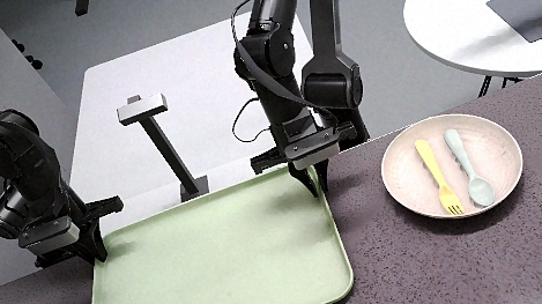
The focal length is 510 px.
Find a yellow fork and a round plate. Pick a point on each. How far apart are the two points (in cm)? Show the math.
Yellow fork: at (427, 157), depth ≈ 75.9 cm
Round plate: at (400, 163), depth ≈ 77.7 cm
Gap in the image plane ≈ 3.8 cm
Depth gap = 77.7 − 75.9 = 1.8 cm
Total distance = √(gap in the image plane² + depth gap²) = √(3.8² + 1.8²) = 4.2 cm
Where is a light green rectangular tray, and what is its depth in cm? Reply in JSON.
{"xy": [223, 253], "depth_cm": 75.7}
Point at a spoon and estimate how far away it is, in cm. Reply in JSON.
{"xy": [482, 186], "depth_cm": 70.6}
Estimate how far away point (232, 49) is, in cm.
132.2
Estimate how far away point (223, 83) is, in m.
1.230
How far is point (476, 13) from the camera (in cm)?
122.9
